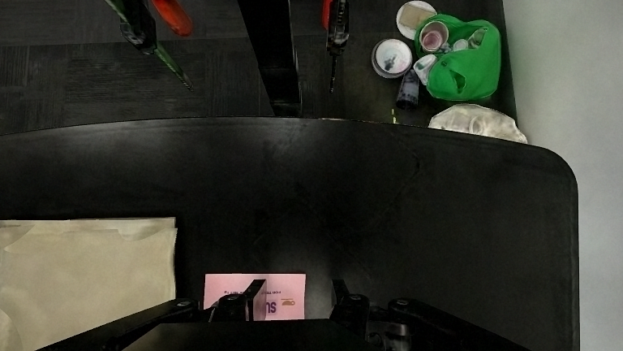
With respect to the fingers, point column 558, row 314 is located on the right.
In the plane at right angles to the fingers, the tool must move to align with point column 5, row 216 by seven inches to the left and two inches up.
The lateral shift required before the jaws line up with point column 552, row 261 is six inches to the right.
